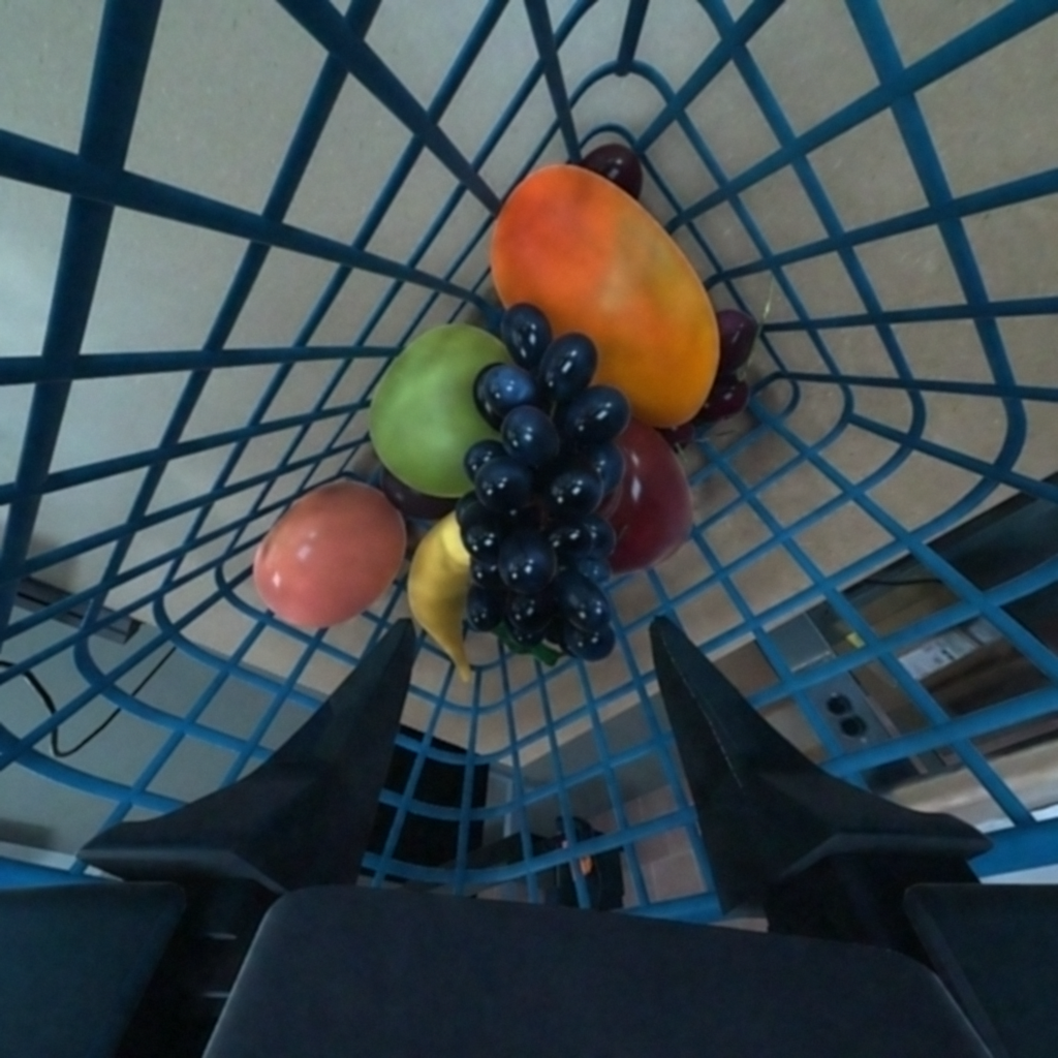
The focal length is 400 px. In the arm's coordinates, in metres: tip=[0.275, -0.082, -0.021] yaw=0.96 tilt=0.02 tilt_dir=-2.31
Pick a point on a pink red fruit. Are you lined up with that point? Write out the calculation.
Pink red fruit: pixel (316, 580)
Going straight down, the gripper lands at: (537, 606)
Offset right in the picture ≈ -0.097 m
Offset up in the picture ≈ -0.013 m, after correcting for the viewing angle (in raw pixels, the point is above the landing spot)
Picture right, in the arm's axes = (cos(yaw), sin(yaw)) = (cos(0.96), sin(0.96)) = (0.574, 0.819)
Picture up, in the arm's axes = (-sin(yaw), cos(yaw)) = (-0.819, 0.574)
Move = offset right × picture right + offset up × picture up = -0.097 × (0.574, 0.819) + (-0.013) × (-0.819, 0.574) = (-0.045, -0.087) m
Goal = tip + move = (0.275, -0.082) + (-0.045, -0.087) = (0.230, -0.169) m
Distance to move = √((-0.045)² + (-0.087)²) = 0.098 m
Lined up (within 0.02 m)? 0.098 ≥ 0.02, so no
